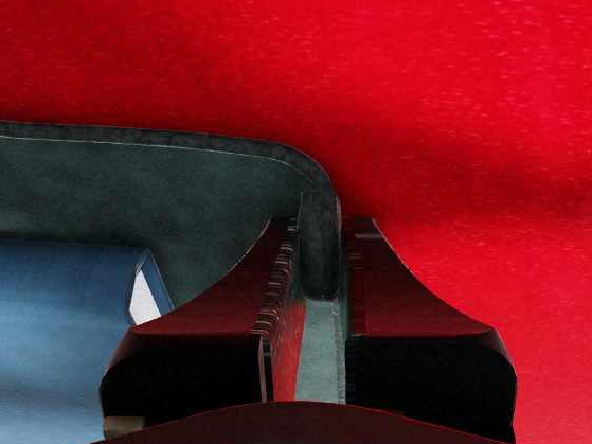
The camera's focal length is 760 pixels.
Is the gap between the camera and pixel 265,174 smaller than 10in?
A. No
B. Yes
B.
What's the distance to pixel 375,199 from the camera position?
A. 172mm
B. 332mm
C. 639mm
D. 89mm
A.
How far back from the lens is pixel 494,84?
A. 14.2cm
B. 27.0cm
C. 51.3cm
A.
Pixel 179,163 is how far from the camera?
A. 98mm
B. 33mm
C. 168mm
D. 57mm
C.
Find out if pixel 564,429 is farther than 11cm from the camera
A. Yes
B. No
A.
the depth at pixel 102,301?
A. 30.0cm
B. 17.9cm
B.
